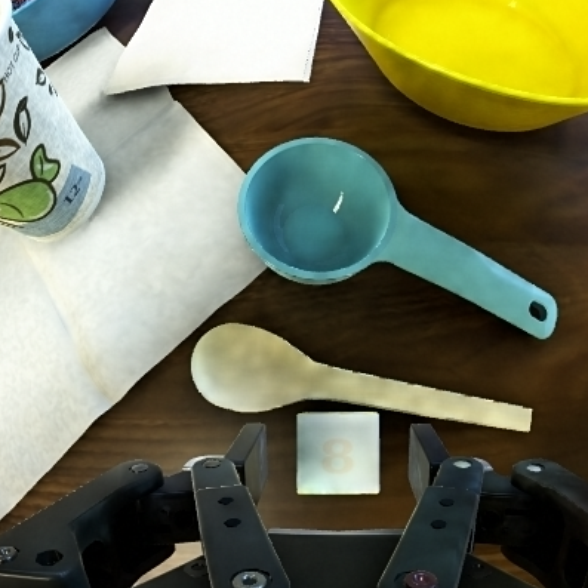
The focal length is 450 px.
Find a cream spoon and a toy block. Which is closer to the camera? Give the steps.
Cream spoon: at (219, 366), depth ~ 18.7 cm
Toy block: at (331, 450), depth ~ 15.7 cm
Depths: 15.7 < 18.7
Closer to the camera: toy block
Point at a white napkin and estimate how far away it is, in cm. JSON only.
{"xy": [249, 11], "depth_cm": 22.9}
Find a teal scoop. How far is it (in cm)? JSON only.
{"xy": [286, 208], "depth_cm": 19.7}
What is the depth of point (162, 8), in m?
0.23
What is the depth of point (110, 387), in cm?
18.7
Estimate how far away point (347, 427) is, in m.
0.16
